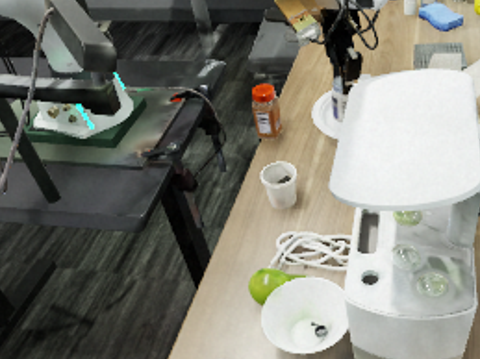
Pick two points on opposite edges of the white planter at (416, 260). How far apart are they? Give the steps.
True span ~ 14.8 cm
Edge pixels: (348, 263), (470, 259)
Apparent span = sqrt((470 - 348)**2 + (263 - 259)**2) = 122 px
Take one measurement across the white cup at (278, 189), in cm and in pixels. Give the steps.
True span ~ 8.0 cm
Edge pixels: (278, 163), (278, 208)
Apparent span = 208 - 163 = 45 px
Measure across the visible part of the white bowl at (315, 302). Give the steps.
True span ~ 10.3 cm
Edge pixels: (304, 278), (304, 352)
Apparent span = 352 - 278 = 74 px
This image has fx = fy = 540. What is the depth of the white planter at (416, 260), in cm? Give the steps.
Distance = focal length * true span / apparent span = 540 * 14.8 / 122 = 65.5 cm
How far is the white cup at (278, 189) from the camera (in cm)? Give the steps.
Distance = focal length * true span / apparent span = 540 * 8.0 / 45 = 96.0 cm
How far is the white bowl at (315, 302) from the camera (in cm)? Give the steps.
Distance = focal length * true span / apparent span = 540 * 10.3 / 74 = 75.2 cm
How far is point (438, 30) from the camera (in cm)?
139.7
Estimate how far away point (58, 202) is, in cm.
110.1
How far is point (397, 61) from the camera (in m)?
1.30
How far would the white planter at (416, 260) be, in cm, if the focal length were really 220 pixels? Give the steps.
Distance = focal length * true span / apparent span = 220 * 14.8 / 122 = 26.7 cm
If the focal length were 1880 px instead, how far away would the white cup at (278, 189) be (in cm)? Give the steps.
Distance = focal length * true span / apparent span = 1880 * 8.0 / 45 = 334.2 cm
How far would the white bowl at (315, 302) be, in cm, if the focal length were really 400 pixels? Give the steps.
Distance = focal length * true span / apparent span = 400 * 10.3 / 74 = 55.7 cm
